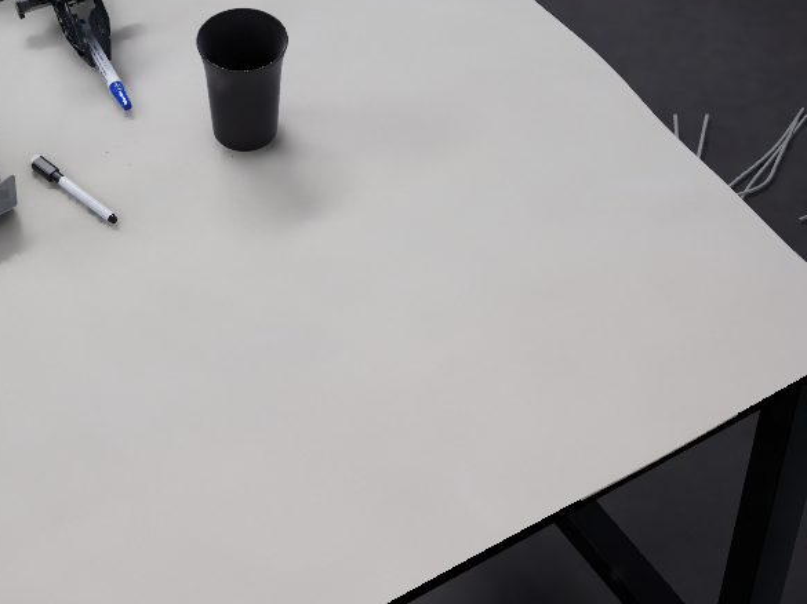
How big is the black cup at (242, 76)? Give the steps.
Actual span: about 13.6 cm
Opposite edges: (242, 8), (242, 151)
Span in the image = 151 - 8 = 143 px
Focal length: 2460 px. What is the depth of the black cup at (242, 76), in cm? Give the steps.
Depth = focal length * actual span / span in the image = 2460 * 13.6 / 143 = 234.0 cm
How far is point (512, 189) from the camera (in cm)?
229.4
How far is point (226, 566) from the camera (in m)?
2.022
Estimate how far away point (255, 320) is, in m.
2.194
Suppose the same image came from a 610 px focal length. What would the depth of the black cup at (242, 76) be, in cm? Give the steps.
Depth = focal length * actual span / span in the image = 610 * 13.6 / 143 = 58.0 cm
